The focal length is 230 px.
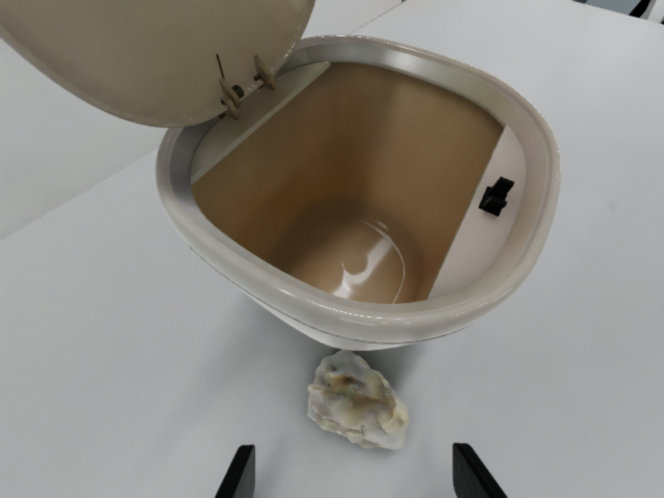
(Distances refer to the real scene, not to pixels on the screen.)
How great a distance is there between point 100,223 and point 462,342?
1.149 feet

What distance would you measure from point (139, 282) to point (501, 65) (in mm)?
552

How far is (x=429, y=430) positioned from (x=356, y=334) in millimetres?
155

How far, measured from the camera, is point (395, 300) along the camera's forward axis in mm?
190

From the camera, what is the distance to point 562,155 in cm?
26.9

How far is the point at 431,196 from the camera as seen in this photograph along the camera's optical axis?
0.532 feet

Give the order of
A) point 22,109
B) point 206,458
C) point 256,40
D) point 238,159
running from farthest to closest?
point 22,109, point 206,458, point 238,159, point 256,40

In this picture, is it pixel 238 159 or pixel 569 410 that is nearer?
pixel 238 159

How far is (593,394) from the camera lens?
0.164 meters

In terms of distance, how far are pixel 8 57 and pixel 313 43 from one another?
621 millimetres

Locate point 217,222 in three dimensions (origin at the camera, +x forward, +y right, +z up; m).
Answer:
(0.119, -0.059, 0.014)

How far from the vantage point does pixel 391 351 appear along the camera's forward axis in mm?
177

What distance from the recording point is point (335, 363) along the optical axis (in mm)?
151

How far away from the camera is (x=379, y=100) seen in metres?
0.135

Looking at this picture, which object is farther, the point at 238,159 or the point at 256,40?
the point at 238,159

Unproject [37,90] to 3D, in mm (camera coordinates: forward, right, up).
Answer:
(332, -427, 230)

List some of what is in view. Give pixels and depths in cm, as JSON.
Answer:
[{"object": "cream bin", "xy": [273, 190], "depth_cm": 16.7}]

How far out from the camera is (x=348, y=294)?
193 millimetres
